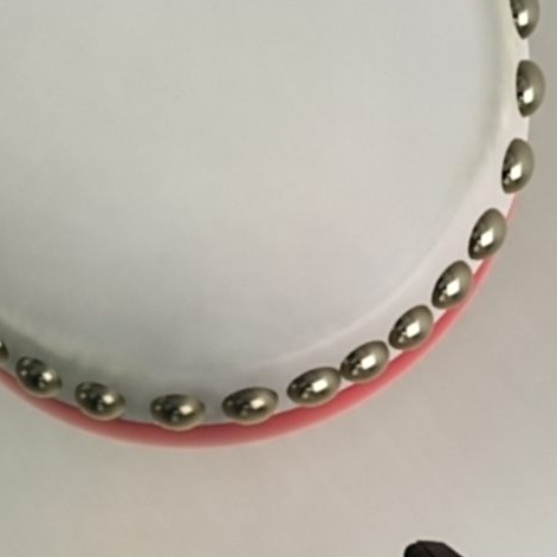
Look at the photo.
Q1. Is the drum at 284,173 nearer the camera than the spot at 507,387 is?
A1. Yes.

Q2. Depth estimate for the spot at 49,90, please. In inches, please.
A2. 4.8 inches.

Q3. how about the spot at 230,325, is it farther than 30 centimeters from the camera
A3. No.

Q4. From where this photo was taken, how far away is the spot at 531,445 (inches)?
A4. 9.0 inches.

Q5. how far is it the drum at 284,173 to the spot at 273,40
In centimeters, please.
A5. 2.1 centimeters.

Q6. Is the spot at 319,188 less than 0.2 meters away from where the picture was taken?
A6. Yes.

